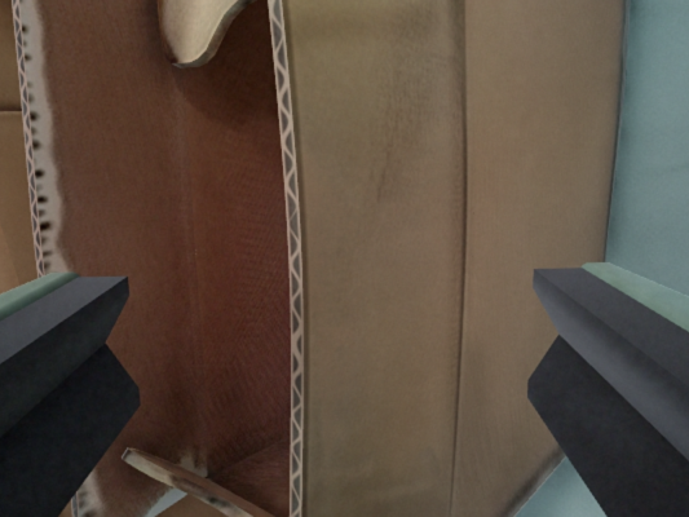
Measured from the camera, the surface at (217, 145) sits behind the surface at (684, 305) by 15.8 centimetres.
Of the pair the surface at (70, 217) and the surface at (314, 481), the one farther out is the surface at (70, 217).
The surface at (680, 232) appears at a camera distance of 24.6 centimetres.
In camera coordinates, the surface at (317, 107) has a depth of 11.1 centimetres.
The straight-line distance between the surface at (314, 481) and the surface at (680, 232) is 19.8 centimetres.
